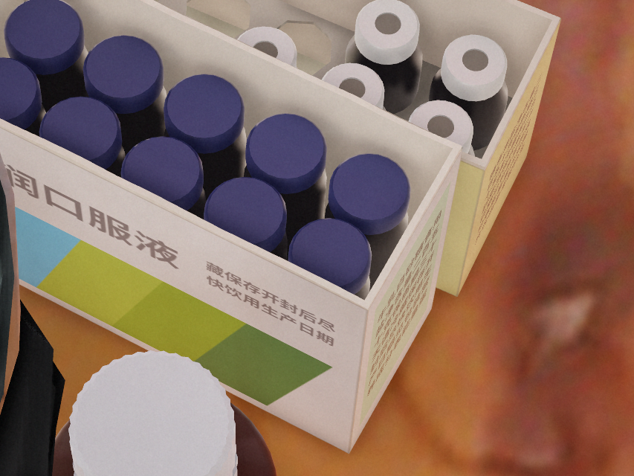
**How far would I have to move to get from the spot at (x=276, y=362) to the spot at (x=510, y=11) in a straight line, in cm?**
As the crow flies, the spot at (x=276, y=362) to the spot at (x=510, y=11) is 8.8 cm.

**how far away is the spot at (x=146, y=44) from the spot at (x=157, y=282)
Use cm.**
Measured in 3D, the distance from the spot at (x=157, y=282) to the spot at (x=146, y=44) is 4.8 cm.

**Give me the depth of the spot at (x=510, y=11). Use cm.**
The spot at (x=510, y=11) has a depth from the camera of 43.3 cm.

**What is the depth value of the spot at (x=161, y=222), in cm?**
Judging by eye, the spot at (x=161, y=222) is 39.5 cm from the camera.

**Camera-to-spot at (x=276, y=362) range, in cm?**
From the viewpoint of this photo, the spot at (x=276, y=362) is 42.4 cm away.

**Would the spot at (x=157, y=282) be more than 90 cm from the camera in this shot?**
No

